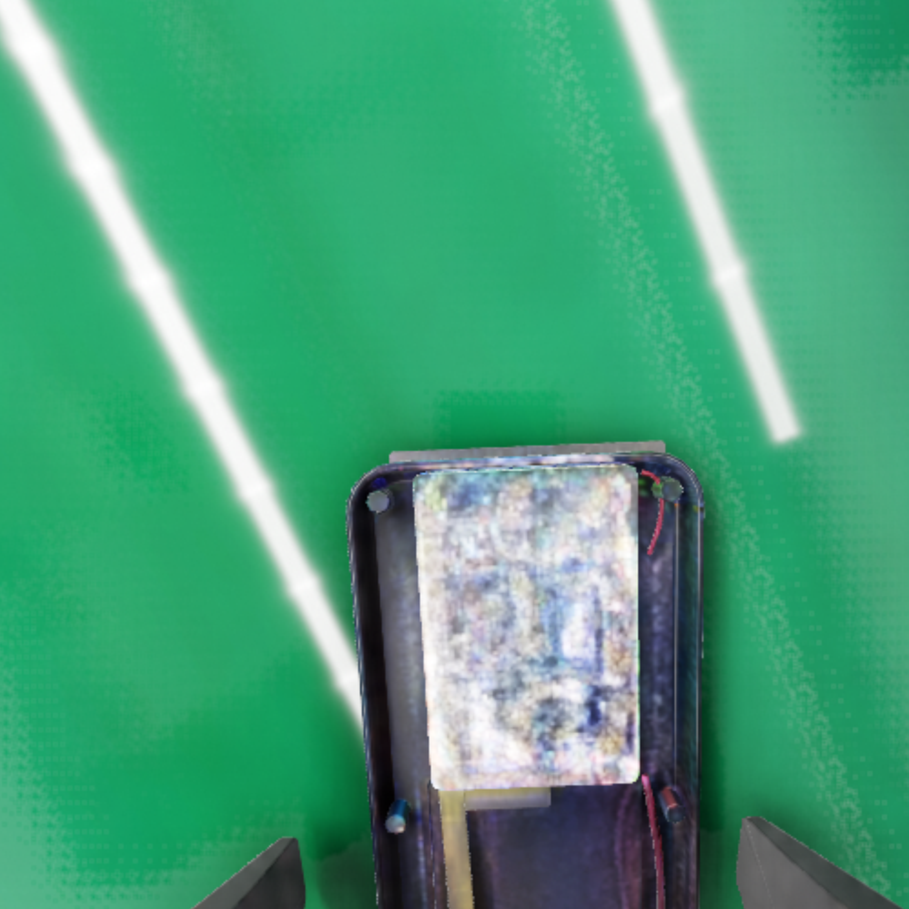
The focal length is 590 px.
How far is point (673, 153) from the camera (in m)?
0.093
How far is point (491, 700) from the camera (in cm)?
9.7
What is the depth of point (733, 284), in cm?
9.6
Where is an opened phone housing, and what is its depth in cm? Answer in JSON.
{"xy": [573, 742], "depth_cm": 9.8}
